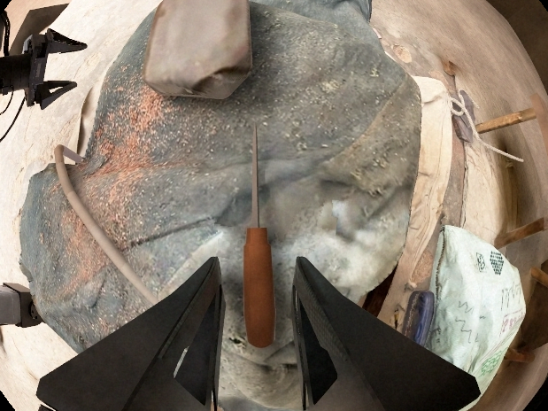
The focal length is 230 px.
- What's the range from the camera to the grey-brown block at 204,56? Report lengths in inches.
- Around 3.6 inches.
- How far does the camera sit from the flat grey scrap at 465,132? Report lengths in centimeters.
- Around 47.3 centimeters.
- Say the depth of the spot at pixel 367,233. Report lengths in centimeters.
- Around 11.7 centimeters.
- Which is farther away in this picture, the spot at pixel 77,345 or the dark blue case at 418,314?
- The dark blue case at 418,314.
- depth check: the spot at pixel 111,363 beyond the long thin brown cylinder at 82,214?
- No.
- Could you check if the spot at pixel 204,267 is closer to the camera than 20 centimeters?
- Yes.
